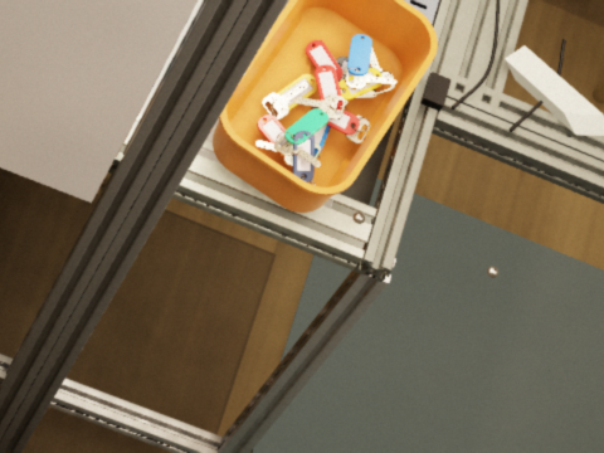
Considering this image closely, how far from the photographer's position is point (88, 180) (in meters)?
2.50

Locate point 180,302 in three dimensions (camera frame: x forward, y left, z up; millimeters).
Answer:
(3304, 157, -98)

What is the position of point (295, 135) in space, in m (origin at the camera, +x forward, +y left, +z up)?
(2.490, 0.007, 0.089)

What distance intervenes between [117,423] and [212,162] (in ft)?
1.95

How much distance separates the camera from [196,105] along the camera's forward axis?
2.33 m

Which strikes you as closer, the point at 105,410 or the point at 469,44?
the point at 469,44

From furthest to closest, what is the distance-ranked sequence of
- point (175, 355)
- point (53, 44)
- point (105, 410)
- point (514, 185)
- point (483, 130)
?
point (514, 185) > point (175, 355) > point (105, 410) > point (483, 130) > point (53, 44)

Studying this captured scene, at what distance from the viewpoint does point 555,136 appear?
2634 millimetres

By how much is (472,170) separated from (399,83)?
94.0cm

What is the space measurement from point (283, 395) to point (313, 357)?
11.4 cm

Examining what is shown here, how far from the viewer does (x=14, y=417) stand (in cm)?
303.5

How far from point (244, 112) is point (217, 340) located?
809 millimetres

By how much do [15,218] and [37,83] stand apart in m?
0.93

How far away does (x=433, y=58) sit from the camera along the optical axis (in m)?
2.54

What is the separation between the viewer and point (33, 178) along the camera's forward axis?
8.295 ft

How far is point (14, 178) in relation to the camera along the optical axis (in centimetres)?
330.9

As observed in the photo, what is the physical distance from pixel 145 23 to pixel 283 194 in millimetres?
303

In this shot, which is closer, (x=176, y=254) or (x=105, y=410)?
(x=105, y=410)

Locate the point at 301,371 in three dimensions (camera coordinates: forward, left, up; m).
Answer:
(2.781, 0.001, -0.158)

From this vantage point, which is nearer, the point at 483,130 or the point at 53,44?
the point at 53,44

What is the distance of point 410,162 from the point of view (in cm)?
257.7

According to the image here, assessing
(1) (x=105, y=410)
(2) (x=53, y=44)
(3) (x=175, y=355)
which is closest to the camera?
(2) (x=53, y=44)

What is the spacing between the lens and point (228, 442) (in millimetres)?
2969
